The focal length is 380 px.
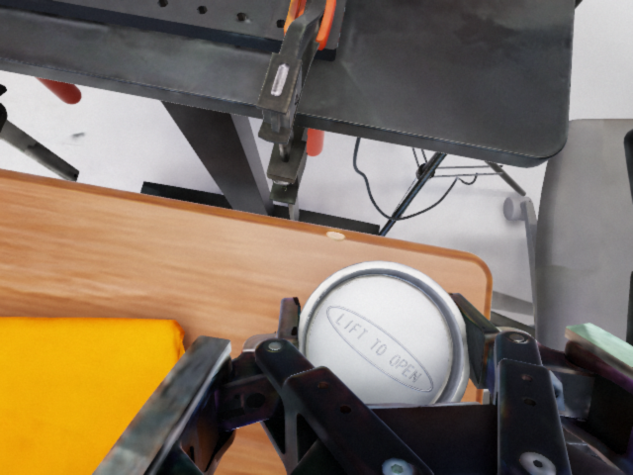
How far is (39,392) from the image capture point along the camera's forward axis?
18.8 centimetres

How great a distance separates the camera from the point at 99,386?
18.9cm

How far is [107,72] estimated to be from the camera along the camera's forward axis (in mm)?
246

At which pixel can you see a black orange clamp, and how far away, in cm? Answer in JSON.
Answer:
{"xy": [300, 55], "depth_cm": 22.4}

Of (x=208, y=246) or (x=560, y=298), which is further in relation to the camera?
(x=560, y=298)

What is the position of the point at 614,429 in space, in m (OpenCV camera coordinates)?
(0.083, 0.053, 0.106)

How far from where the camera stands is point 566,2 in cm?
26.9

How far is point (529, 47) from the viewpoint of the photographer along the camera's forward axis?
260 millimetres

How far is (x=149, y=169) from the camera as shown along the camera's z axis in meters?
1.01

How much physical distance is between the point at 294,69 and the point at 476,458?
0.606 feet

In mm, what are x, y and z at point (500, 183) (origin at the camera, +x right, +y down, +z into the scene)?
(496, -145, 1031)

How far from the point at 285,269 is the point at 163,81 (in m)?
0.14

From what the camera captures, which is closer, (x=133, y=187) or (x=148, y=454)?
(x=148, y=454)

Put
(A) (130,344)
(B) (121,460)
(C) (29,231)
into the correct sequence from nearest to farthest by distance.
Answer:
(B) (121,460)
(A) (130,344)
(C) (29,231)

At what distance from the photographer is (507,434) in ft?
0.25

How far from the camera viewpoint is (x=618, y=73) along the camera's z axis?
110.2 cm

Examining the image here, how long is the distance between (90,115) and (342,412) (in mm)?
1187

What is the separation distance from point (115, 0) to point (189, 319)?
0.21 metres
